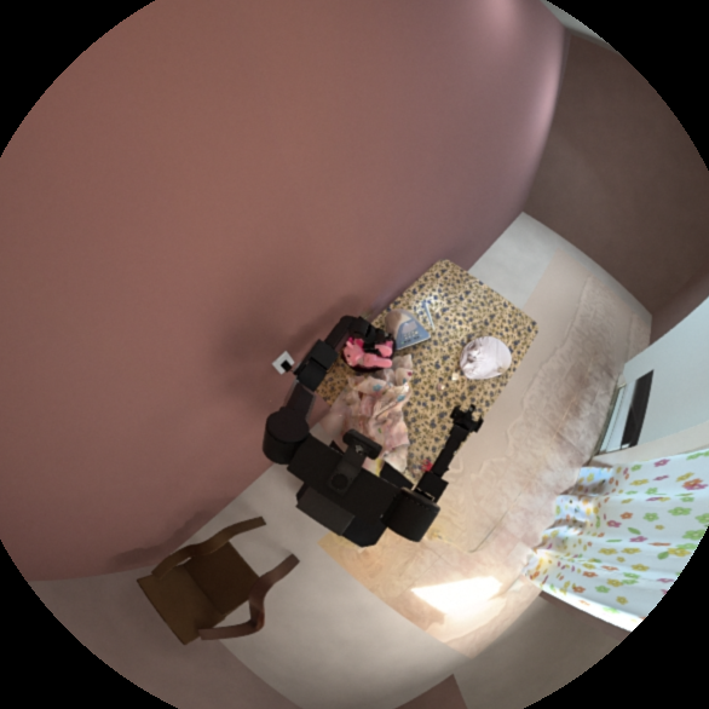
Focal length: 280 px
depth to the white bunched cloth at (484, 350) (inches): 54
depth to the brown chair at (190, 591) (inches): 42
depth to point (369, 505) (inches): 23
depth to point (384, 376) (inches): 53
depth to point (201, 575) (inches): 47
